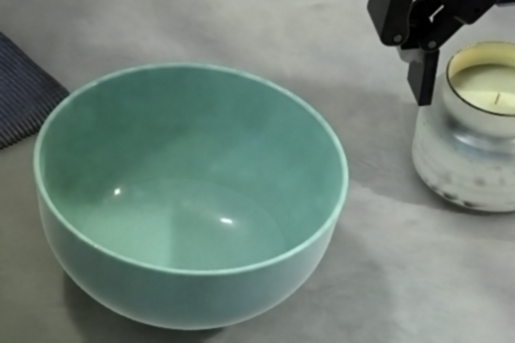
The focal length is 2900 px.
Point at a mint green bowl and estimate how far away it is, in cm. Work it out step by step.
Location: (159, 147)
Endpoints: (37, 196), (345, 196)
Size in the image = 345 - 37 = 308 px
Physical size ≈ 14.8 cm
Depth = focal length · physical size / size in the image = 2900 · 14.8 / 308 = 139.4 cm
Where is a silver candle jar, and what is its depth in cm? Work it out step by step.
Location: (471, 119)
Endpoints: (476, 211), (510, 42)
Size in the image = √((510 - 476)² + (211 - 42)²) = 172 px
Physical size ≈ 9.1 cm
Depth = focal length · physical size / size in the image = 2900 · 9.1 / 172 = 153.4 cm
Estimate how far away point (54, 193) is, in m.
1.41
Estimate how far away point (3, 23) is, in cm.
155.7
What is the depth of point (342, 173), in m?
1.40
